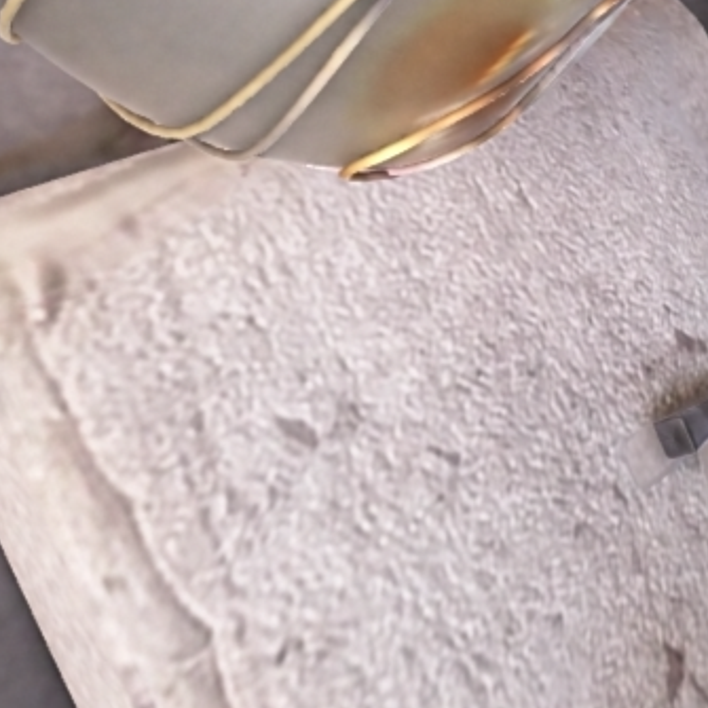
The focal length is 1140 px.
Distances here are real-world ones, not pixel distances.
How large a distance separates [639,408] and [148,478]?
269mm

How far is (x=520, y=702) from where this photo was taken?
50.8 cm

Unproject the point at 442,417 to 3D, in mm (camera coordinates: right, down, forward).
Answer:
(40, 28, 518)

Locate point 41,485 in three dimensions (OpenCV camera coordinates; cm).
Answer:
(-10.5, 4.3, 41.8)

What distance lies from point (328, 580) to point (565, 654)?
0.417 feet

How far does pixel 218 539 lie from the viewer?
448 mm

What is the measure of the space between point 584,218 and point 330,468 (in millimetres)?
211

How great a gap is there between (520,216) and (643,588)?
0.191 meters

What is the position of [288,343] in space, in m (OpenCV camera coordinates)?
(-0.026, -0.005, 0.483)

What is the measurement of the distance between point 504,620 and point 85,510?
19.1 cm

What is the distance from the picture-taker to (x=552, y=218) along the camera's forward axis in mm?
585

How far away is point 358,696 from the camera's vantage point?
46.6cm

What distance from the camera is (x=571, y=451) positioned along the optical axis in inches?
21.95

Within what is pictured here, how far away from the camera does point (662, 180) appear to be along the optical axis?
643mm

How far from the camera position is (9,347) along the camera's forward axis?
421mm

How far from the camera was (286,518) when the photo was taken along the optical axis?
1.527ft

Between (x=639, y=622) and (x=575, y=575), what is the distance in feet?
0.146

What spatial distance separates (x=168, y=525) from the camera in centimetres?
43.9
